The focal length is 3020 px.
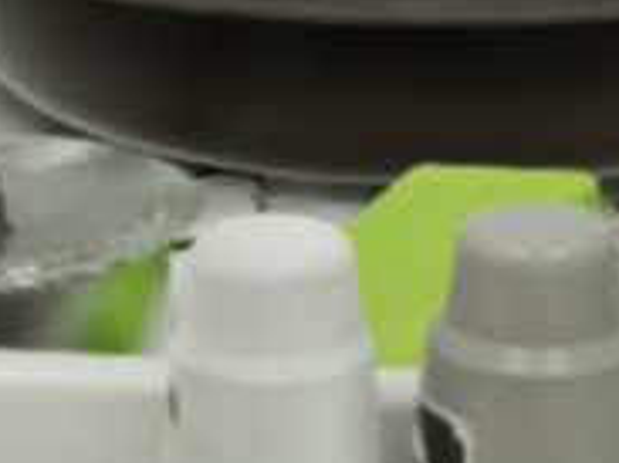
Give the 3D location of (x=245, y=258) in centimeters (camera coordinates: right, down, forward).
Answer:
(-1.1, 0.5, 51.7)

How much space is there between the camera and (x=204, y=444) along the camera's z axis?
0.53 m

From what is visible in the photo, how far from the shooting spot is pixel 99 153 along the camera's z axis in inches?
26.78

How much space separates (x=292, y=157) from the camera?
77.0 centimetres

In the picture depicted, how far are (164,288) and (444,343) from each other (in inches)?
5.04

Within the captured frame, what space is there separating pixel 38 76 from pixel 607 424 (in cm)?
31.0

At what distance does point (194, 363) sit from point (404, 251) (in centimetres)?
15.1

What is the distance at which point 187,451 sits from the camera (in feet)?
1.73

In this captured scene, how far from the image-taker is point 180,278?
722 mm

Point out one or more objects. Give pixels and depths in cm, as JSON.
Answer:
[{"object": "silver metal cookware", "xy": [89, 207], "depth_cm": 64.9}, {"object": "black frying pan", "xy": [367, 52], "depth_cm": 73.8}, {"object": "small white shaker", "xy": [312, 444], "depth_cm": 52.2}]

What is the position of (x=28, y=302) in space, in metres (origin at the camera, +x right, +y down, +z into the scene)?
(-0.057, 0.014, 0.613)

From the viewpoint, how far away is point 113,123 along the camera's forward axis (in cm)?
79.2

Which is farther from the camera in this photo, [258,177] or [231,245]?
[258,177]

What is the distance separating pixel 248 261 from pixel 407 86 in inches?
9.20

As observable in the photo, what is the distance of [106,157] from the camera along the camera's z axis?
2.224ft

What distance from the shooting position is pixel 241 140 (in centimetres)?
77.0
